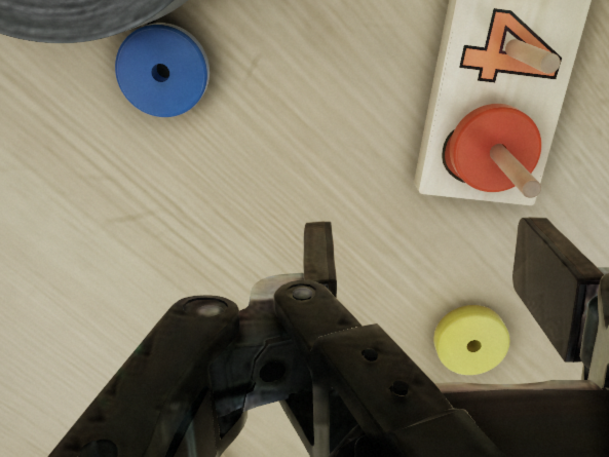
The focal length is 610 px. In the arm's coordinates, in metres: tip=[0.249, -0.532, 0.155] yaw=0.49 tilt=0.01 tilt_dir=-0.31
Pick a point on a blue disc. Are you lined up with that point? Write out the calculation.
Blue disc: at (174, 88)
Spot straight below the gripper: (373, 141)
Offset right in the picture ~ -0.085 m
Offset up in the picture ~ 0.028 m
Picture right, in the arm's axes = (cos(yaw), sin(yaw)) = (cos(0.49), sin(0.49)) = (0.882, 0.471)
Picture up, in the arm's axes = (-sin(yaw), cos(yaw)) = (-0.471, 0.882)
Move = offset right * picture right + offset up * picture up = -0.085 * (0.882, 0.471) + 0.028 * (-0.471, 0.882) = (-0.088, -0.015) m
Target = tip + move = (0.249, -0.532) + (-0.088, -0.015) = (0.161, -0.547) m
Length of the move = sqrt((-0.088)**2 + (-0.015)**2) = 0.089 m
Lined up (within 0.02 m)? 0.089 >= 0.02, so no
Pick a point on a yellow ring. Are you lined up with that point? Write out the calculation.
Yellow ring: at (462, 345)
Spot straight below the gripper: (373, 141)
Offset right in the picture ~ 0.044 m
Offset up in the picture ~ -0.103 m
Picture right, in the arm's axes = (cos(yaw), sin(yaw)) = (cos(0.49), sin(0.49)) = (0.882, 0.471)
Picture up, in the arm's axes = (-sin(yaw), cos(yaw)) = (-0.471, 0.882)
Move = offset right * picture right + offset up * picture up = 0.044 * (0.882, 0.471) + (-0.103) * (-0.471, 0.882) = (0.087, -0.070) m
Target = tip + move = (0.249, -0.532) + (0.087, -0.070) = (0.336, -0.602) m
Length of the move = sqrt(0.087**2 + (-0.070)**2) = 0.112 m
Lined up (within 0.02 m)? 0.112 >= 0.02, so no
